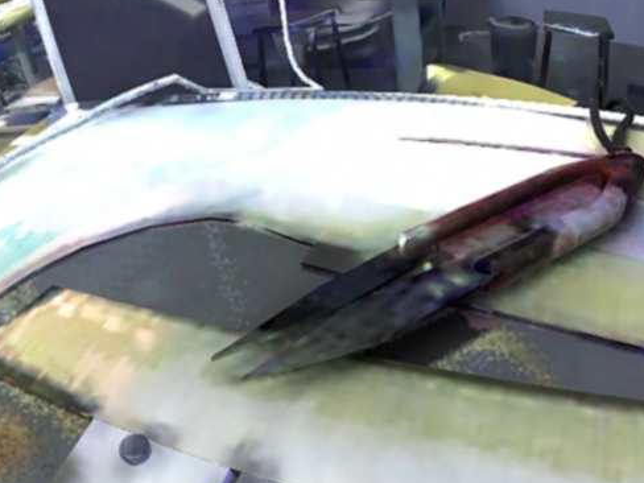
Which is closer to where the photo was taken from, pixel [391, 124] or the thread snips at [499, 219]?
The thread snips at [499, 219]
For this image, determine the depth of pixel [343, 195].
13.7cm
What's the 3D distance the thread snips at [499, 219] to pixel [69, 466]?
10.2cm
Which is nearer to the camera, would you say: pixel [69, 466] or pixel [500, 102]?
Pixel [69, 466]
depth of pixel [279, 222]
13.2cm
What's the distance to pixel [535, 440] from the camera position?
7.4cm
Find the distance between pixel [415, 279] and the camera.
9.8cm
